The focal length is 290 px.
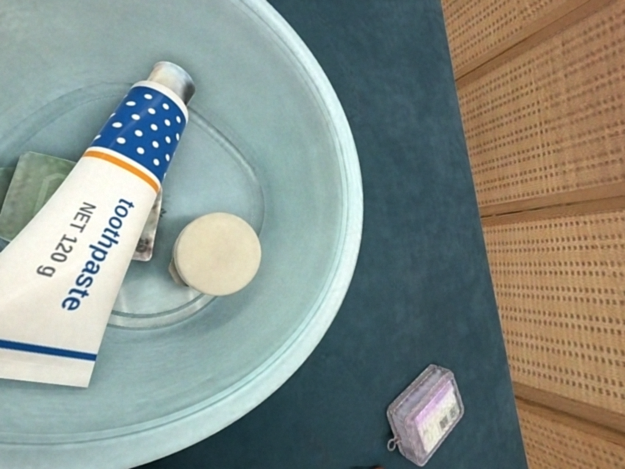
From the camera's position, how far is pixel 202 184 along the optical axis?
22.7 centimetres

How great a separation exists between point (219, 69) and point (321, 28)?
0.551 ft

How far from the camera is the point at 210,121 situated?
23.6cm

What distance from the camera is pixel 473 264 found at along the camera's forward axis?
1.372ft

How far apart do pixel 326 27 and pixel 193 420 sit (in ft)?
1.203

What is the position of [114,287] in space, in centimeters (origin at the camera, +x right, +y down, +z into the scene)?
(-10.2, 2.8, 14.9)

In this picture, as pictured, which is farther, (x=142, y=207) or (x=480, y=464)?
(x=480, y=464)

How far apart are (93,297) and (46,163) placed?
0.289ft

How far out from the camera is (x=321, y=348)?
275 millimetres

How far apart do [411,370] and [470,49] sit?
1133 millimetres

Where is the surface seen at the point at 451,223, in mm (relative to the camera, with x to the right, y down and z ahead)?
(192, -16, 400)

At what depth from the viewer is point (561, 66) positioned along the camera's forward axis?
79.5cm

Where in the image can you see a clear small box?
(428, 413)

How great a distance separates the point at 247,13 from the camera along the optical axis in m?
0.172

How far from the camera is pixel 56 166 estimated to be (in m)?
0.167

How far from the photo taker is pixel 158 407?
137mm

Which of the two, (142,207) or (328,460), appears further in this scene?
(328,460)

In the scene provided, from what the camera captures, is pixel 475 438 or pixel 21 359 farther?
pixel 475 438
